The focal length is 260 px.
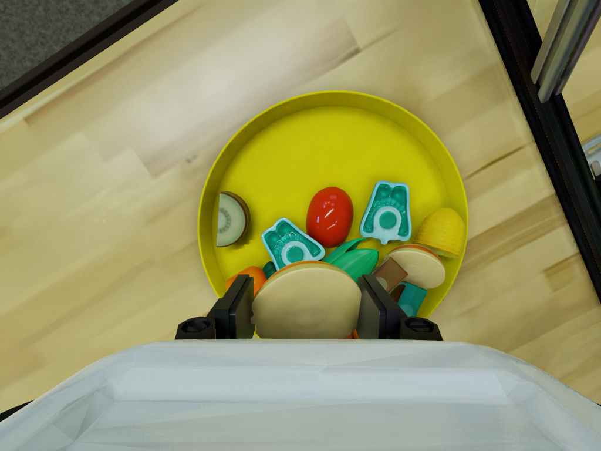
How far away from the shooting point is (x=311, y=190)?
255 mm

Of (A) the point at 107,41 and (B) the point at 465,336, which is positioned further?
(B) the point at 465,336

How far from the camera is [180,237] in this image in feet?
0.866

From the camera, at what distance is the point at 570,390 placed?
0.047 meters

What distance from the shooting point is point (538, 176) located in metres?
0.261

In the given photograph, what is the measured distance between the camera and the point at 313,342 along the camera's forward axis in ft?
0.198

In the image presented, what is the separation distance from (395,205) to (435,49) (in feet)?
0.479

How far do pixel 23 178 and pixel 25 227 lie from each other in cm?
4.8

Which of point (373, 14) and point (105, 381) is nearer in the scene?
point (105, 381)

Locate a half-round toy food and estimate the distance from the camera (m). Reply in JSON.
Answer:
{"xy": [230, 206], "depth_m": 0.233}

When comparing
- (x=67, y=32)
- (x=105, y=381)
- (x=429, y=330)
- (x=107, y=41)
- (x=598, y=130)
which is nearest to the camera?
(x=105, y=381)

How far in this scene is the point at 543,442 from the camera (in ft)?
0.128

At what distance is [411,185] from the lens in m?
0.256

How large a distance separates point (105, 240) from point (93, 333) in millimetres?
103

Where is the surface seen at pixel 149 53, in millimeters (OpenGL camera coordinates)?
(-135, 154, -236)

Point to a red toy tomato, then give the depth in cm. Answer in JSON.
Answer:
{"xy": [335, 204], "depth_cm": 23.7}

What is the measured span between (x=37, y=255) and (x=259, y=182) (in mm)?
235

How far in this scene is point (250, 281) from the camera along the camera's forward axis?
0.125 metres

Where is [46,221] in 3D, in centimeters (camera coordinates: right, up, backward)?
(-24.9, 0.4, -25.9)

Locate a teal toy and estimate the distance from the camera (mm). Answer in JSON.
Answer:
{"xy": [391, 203], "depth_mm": 243}
